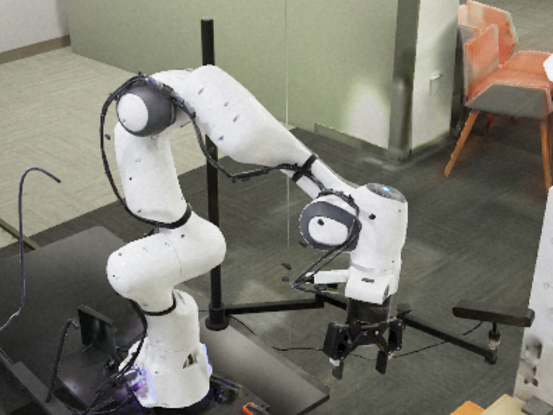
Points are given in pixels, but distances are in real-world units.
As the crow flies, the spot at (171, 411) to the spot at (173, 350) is 0.18 metres.
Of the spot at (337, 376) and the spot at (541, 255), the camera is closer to the spot at (337, 376).
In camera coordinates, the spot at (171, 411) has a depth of 1.87 metres.
